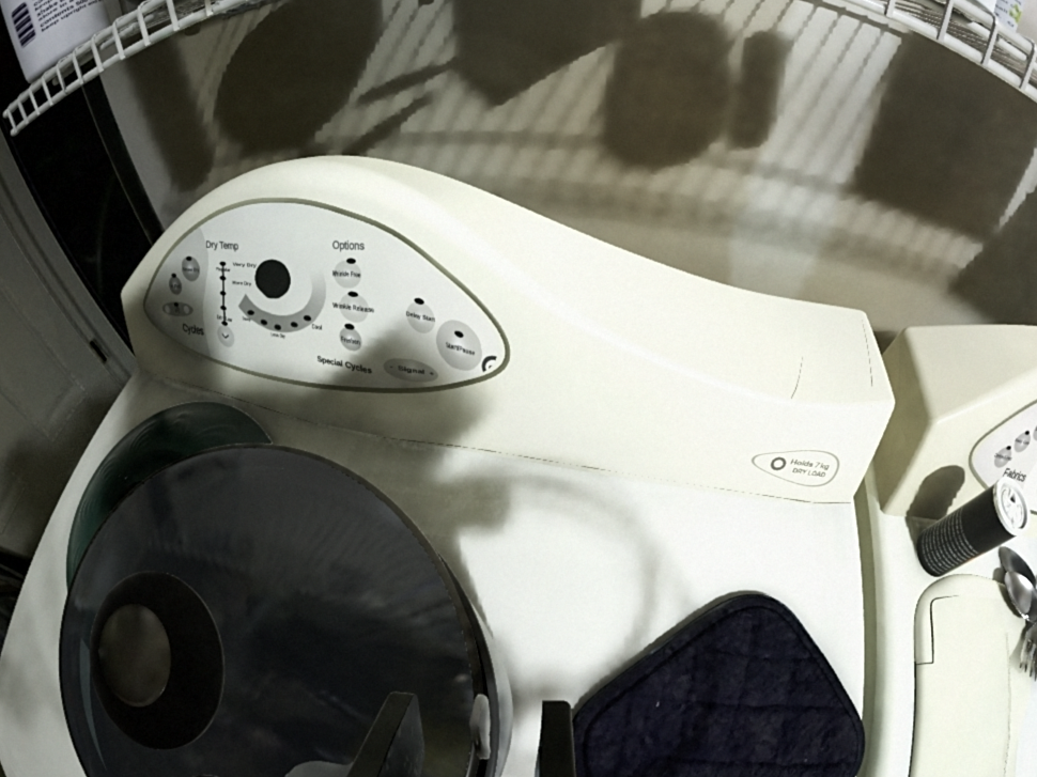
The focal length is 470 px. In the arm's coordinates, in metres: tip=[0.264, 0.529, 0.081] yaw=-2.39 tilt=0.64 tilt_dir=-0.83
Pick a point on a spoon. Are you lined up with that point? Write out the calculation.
Spoon: at (1022, 588)
Spot straight below the gripper: (489, 724)
Offset right in the picture: about 0.411 m
Offset up in the picture: about 0.013 m
Picture right, in the arm's axes = (cos(yaw), sin(yaw)) = (cos(-2.39), sin(-2.39)) = (-0.731, -0.683)
Picture up, in the arm's axes = (-sin(yaw), cos(yaw)) = (0.683, -0.731)
Move = offset right * picture right + offset up * picture up = 0.411 * (-0.731, -0.683) + 0.013 * (0.683, -0.731) = (-0.292, -0.290) m
Goal = tip + move = (0.264, 0.529) + (-0.292, -0.290) = (-0.028, 0.239) m
Distance to move = sqrt((-0.292)^2 + (-0.290)^2) = 0.412 m
Lined up (within 0.02 m)? 0.412 >= 0.02, so no
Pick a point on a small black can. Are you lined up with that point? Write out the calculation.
Small black can: at (961, 534)
Spot straight below the gripper: (489, 724)
Offset right in the picture: about 0.299 m
Offset up in the picture: about 0.065 m
Picture right, in the arm's axes = (cos(yaw), sin(yaw)) = (cos(-2.39), sin(-2.39)) = (-0.731, -0.683)
Picture up, in the arm's axes = (-sin(yaw), cos(yaw)) = (0.683, -0.731)
Move = offset right * picture right + offset up * picture up = 0.299 * (-0.731, -0.683) + 0.065 * (0.683, -0.731) = (-0.174, -0.252) m
Goal = tip + move = (0.264, 0.529) + (-0.174, -0.252) = (0.090, 0.277) m
Distance to move = sqrt((-0.174)^2 + (-0.252)^2) = 0.306 m
Lined up (within 0.02 m)? 0.306 >= 0.02, so no
